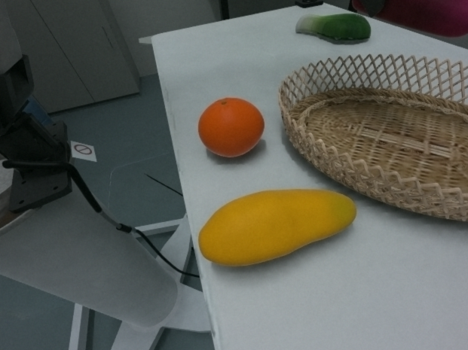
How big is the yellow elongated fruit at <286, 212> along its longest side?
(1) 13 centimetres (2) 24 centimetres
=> 1
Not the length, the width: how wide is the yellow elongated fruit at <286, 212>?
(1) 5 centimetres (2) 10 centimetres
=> 1
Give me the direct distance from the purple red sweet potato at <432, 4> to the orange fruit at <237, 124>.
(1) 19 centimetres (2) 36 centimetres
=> 1
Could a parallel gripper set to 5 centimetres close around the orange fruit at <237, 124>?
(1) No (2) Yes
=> 1
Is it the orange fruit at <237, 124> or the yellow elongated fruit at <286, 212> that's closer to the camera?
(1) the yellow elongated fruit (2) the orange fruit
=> 1
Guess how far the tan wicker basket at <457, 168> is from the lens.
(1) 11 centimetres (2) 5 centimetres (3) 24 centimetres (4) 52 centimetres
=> 3
